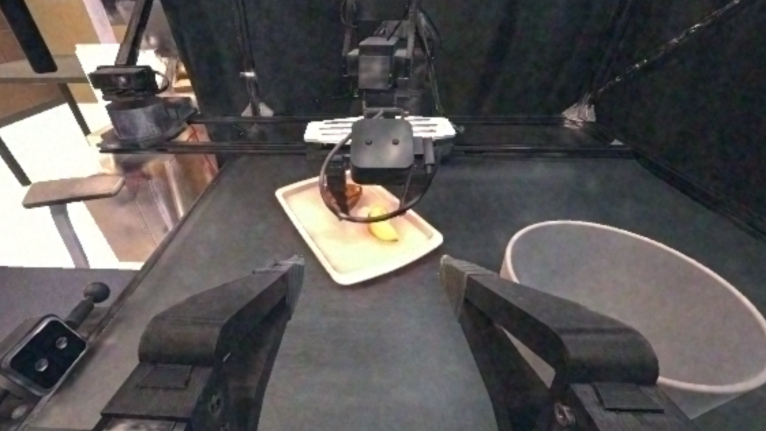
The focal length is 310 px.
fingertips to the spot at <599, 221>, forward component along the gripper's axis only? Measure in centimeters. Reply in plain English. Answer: Moving straight along its axis, the tool tip reaches the level of the spot at <599, 221> after 25.6 cm.
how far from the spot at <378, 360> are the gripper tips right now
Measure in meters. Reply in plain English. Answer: From the fingertips, the distance to the spot at <378, 360> comes to 0.153 m.
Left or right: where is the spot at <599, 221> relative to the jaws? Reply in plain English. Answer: For alignment with the spot at <599, 221>, the direction of travel is right.
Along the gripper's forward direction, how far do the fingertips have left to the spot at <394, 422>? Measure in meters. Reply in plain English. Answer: The spot at <394, 422> lies ahead of the gripper tips, along the gripper axis, by 0.014 m.
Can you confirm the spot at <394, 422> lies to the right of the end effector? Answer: yep
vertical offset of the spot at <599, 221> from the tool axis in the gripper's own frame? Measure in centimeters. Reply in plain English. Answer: The TCP, moving up or down in the gripper's frame to center on the spot at <599, 221>, needs to go 10.1 cm down.
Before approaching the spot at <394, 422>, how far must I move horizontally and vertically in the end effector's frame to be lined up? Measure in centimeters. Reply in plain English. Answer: The sideways and vertical offset from the gripper's axis to the spot at <394, 422> is 2.3 cm right and 14.8 cm down.
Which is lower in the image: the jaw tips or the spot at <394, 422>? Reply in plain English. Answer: The spot at <394, 422> is lower in the image.
